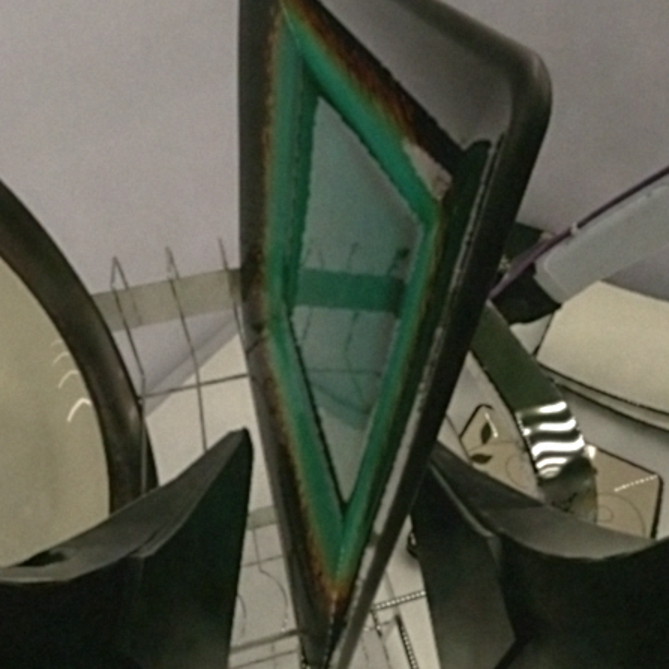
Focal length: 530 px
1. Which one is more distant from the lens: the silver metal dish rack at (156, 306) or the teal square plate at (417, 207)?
The silver metal dish rack.
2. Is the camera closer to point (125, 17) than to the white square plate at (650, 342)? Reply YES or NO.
YES.
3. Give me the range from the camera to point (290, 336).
0.257 metres.
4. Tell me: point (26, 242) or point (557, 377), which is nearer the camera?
Point (26, 242).
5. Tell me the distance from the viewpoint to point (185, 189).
0.657 metres.
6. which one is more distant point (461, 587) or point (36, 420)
Point (36, 420).
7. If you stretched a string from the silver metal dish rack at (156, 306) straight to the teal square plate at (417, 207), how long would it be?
0.249 metres.
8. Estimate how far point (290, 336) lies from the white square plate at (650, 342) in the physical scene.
0.665 metres.
